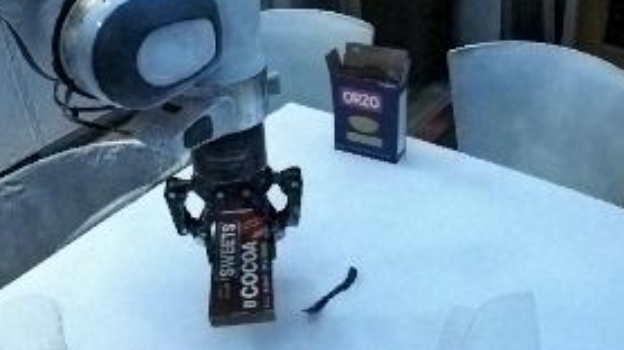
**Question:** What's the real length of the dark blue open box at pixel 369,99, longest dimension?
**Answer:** 17.5 centimetres

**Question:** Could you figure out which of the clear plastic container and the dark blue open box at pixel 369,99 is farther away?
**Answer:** The dark blue open box

